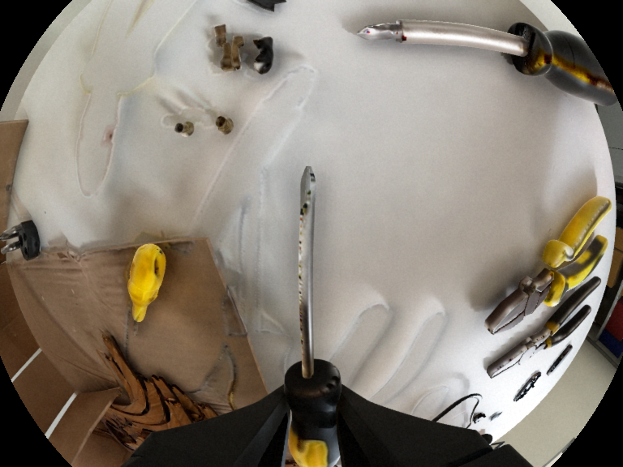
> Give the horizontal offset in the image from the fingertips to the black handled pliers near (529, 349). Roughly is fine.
right by 16 cm
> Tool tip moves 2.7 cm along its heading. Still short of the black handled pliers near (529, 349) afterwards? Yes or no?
no
